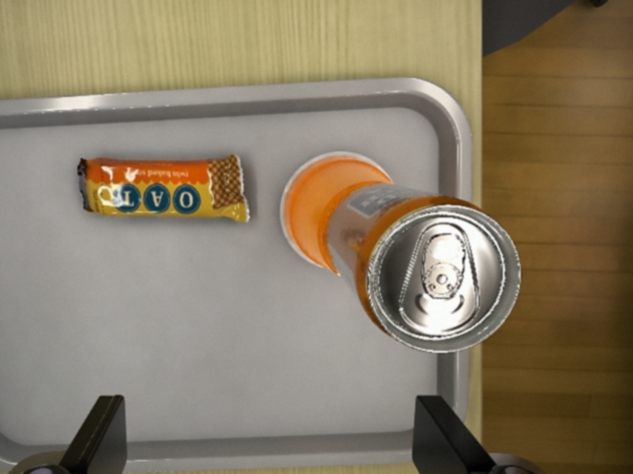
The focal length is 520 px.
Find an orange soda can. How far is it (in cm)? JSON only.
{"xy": [421, 283], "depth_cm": 18.6}
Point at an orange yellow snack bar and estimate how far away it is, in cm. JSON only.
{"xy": [103, 181], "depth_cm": 37.9}
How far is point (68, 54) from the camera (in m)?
0.395
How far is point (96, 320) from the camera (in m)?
0.424
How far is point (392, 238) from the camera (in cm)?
18.6
